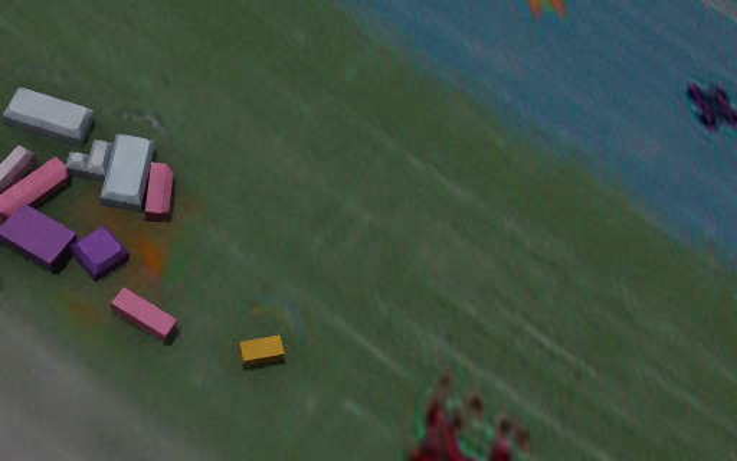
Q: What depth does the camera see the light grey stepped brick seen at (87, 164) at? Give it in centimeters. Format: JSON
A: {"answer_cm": 17.9}
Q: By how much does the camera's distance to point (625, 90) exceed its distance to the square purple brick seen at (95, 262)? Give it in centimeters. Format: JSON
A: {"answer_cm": 7.0}
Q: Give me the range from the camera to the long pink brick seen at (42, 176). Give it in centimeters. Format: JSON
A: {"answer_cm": 17.4}
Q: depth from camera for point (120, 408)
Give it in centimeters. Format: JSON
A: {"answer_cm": 15.9}
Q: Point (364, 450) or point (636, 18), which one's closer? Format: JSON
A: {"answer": "point (364, 450)"}
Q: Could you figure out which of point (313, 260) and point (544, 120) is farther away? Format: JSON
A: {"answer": "point (544, 120)"}
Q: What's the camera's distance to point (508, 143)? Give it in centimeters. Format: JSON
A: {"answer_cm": 21.6}
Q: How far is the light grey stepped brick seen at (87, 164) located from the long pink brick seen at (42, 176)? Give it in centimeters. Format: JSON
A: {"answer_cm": 0.9}
